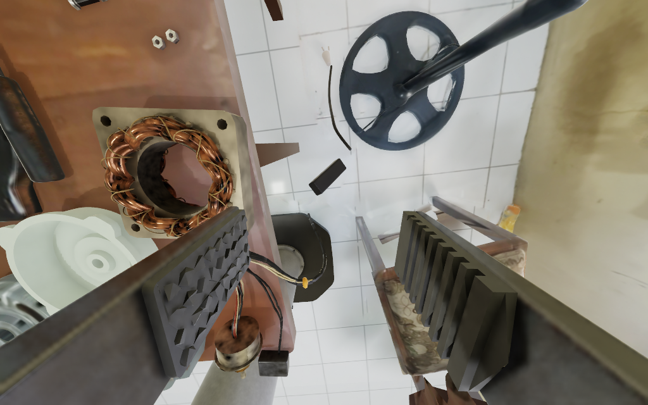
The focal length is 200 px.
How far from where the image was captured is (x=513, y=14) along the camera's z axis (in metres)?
0.29

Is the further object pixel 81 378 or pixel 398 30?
pixel 398 30

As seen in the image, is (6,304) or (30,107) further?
(6,304)

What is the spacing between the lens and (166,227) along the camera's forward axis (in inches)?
5.65

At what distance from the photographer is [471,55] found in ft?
1.28

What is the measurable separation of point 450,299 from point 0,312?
1.256ft

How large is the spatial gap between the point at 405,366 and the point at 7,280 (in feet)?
2.83

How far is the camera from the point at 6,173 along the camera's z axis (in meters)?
0.16

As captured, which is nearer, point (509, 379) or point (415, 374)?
point (509, 379)

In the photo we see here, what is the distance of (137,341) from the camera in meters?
0.03

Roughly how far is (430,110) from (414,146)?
147 mm

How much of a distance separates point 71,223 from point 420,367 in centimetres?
84.2

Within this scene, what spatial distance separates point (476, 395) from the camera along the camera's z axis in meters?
0.64

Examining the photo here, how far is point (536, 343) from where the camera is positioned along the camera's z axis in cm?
2.8

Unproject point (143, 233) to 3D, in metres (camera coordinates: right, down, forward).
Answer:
(-0.143, 0.025, 0.156)

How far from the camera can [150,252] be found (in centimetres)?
17.7

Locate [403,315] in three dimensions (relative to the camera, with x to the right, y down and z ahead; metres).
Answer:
(0.223, 0.318, 0.552)
